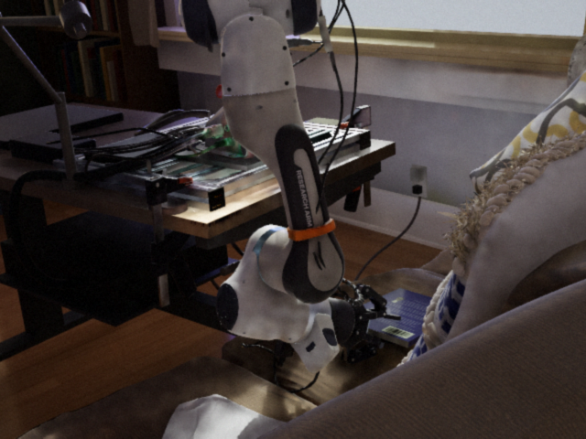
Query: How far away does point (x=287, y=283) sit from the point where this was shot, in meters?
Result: I'd say 1.19 m.
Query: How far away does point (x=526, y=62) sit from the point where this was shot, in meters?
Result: I'd say 2.45 m.
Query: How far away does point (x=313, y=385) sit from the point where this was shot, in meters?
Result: I'd say 1.40 m.
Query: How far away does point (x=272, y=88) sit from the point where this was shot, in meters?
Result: I'd say 1.18 m.
